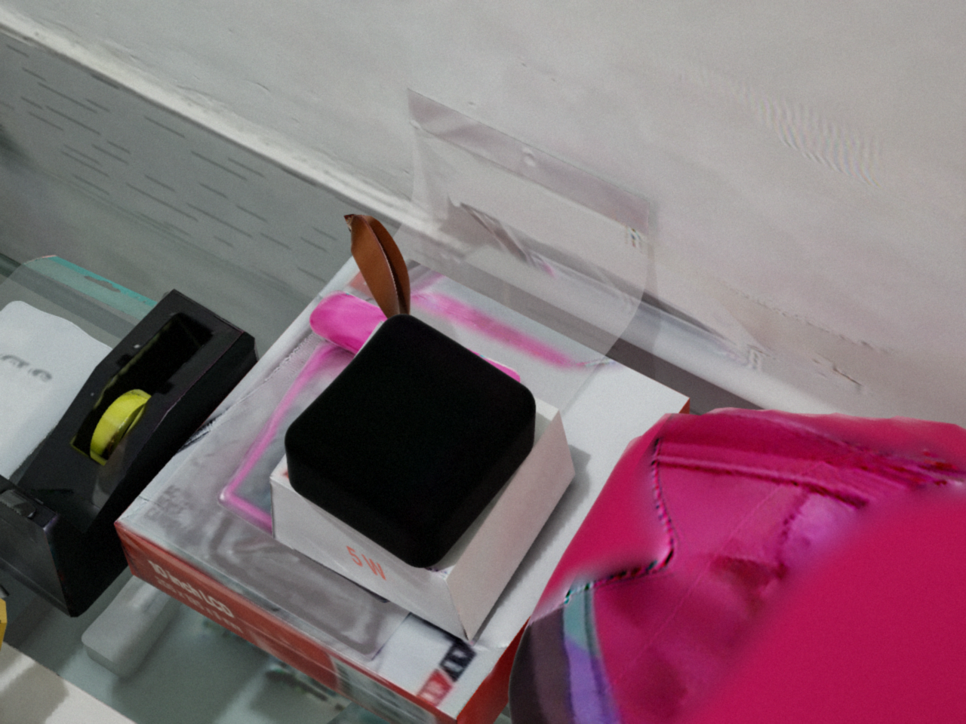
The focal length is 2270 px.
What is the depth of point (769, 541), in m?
0.968
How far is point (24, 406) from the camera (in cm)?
119.7
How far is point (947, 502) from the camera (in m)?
0.957
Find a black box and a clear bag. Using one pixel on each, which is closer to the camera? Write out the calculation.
Black box: pixel (445, 424), depth ≈ 98.5 cm
Clear bag: pixel (472, 231), depth ≈ 116.8 cm
Depths: 98.5 < 116.8
Answer: black box
